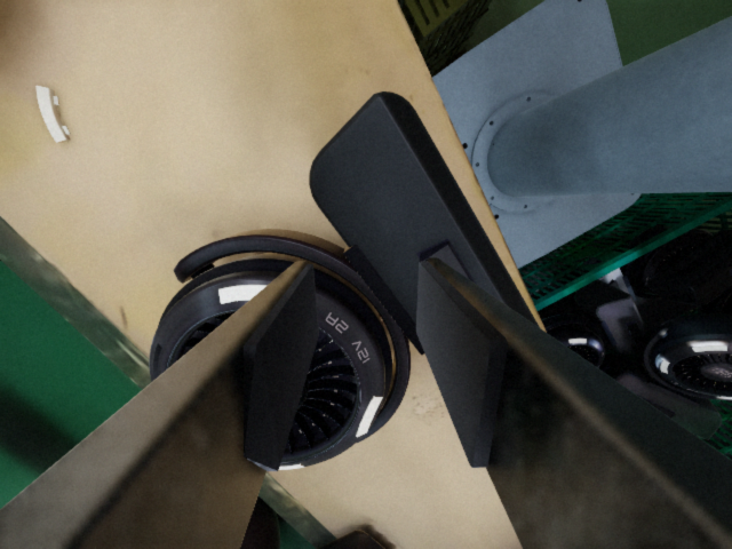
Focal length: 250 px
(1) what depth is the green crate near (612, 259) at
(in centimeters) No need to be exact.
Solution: That's 65 cm.
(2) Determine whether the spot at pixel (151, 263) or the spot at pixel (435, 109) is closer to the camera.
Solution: The spot at pixel (435, 109) is nearer.
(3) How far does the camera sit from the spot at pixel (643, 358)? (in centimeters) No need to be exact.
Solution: The camera is 56 cm from the spot at pixel (643, 358).
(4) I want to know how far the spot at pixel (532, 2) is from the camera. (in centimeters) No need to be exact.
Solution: Roughly 78 cm.
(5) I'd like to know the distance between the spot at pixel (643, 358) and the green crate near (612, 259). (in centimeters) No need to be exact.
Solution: Approximately 24 cm.
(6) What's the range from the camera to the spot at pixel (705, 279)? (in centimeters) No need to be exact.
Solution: The spot at pixel (705, 279) sits about 53 cm away.
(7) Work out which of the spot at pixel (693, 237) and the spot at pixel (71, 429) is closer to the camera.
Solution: The spot at pixel (71, 429).
